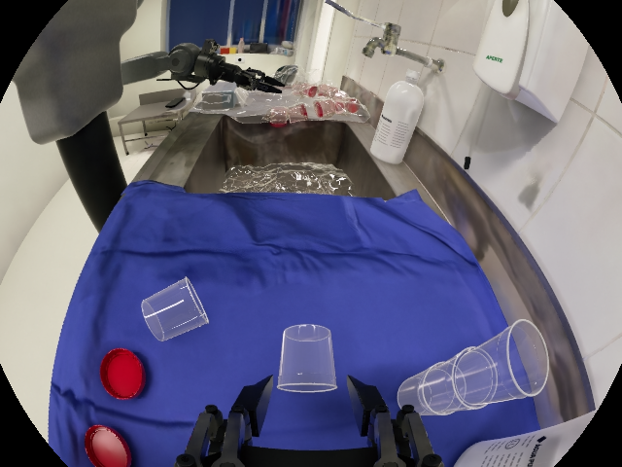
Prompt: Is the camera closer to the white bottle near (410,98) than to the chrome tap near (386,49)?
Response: Nope.

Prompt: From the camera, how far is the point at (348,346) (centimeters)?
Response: 21.6

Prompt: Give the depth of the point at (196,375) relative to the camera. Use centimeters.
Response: 17.1

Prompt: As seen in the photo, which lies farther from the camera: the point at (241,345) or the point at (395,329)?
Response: point at (395,329)

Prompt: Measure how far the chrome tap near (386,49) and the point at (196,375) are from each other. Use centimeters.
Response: 56.4

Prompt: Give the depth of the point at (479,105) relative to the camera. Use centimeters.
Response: 28.3

